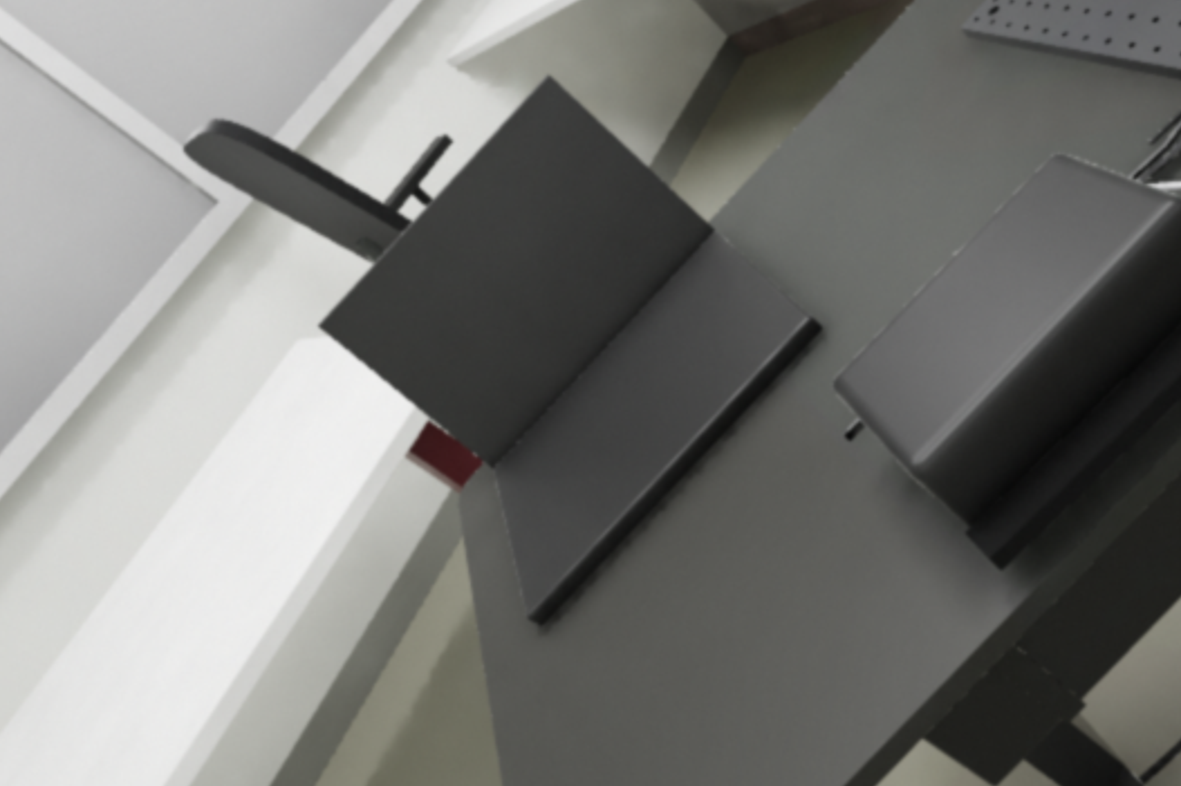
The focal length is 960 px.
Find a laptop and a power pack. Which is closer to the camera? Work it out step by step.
Laptop: at (465, 316), depth ≈ 97.1 cm
Power pack: at (964, 395), depth ≈ 50.3 cm
Compare the depths: 50.3 < 97.1
Closer to the camera: power pack
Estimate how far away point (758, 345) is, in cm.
79.7
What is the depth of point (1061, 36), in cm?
78.4
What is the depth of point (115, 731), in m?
1.229
